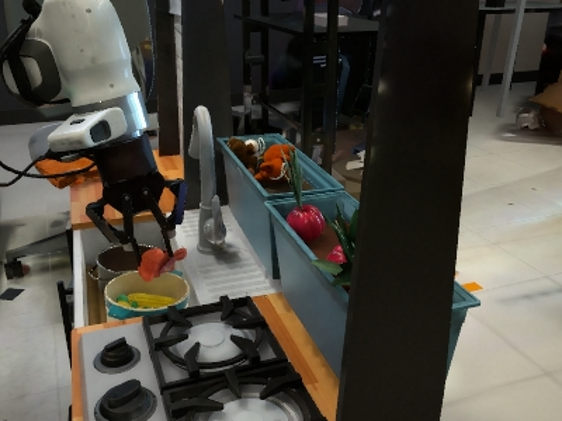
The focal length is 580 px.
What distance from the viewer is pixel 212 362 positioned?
609 millimetres

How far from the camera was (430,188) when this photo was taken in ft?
1.248

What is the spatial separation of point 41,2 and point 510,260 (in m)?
1.798

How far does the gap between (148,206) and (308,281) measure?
11.53 inches

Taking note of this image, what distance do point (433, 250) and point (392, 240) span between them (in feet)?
0.115

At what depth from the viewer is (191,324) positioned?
66.5cm

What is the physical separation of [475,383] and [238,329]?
1.036m

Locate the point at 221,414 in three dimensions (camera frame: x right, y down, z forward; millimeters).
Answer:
(-57, 195, 549)

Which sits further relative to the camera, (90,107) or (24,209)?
(24,209)

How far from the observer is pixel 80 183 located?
3.809 ft

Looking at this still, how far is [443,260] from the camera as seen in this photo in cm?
40.7

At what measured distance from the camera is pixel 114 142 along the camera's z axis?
719mm

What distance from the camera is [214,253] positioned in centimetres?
89.6

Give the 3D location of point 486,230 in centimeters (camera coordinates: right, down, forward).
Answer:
(83.3, 8.3, 234.9)

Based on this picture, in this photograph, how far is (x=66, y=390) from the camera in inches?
56.94

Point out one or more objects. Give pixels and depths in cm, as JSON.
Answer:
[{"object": "small pink plush rabbit", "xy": [151, 268], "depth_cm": 78.4}, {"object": "brown plush toy", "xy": [249, 153], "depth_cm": 85.6}, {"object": "gray faucet lever", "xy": [217, 233], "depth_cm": 84.0}, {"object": "red toy radish", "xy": [305, 216], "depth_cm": 61.5}]

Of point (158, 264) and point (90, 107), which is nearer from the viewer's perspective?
point (90, 107)
